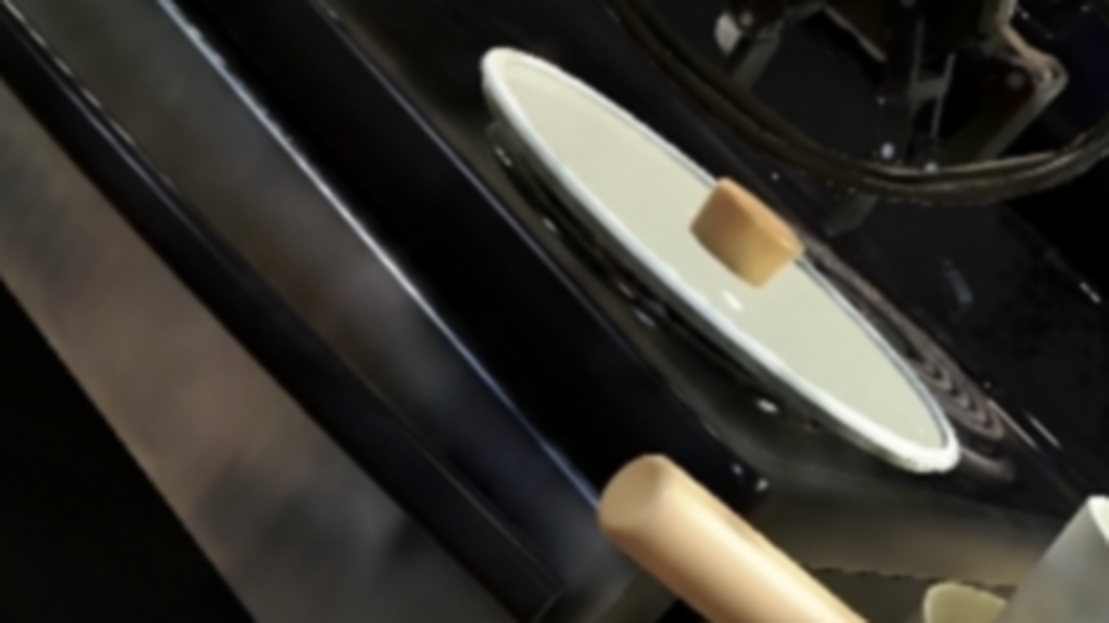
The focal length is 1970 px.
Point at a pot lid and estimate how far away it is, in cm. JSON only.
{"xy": [720, 289], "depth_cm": 73.7}
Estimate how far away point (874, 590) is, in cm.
78.1
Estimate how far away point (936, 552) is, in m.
0.792
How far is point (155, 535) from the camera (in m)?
0.718
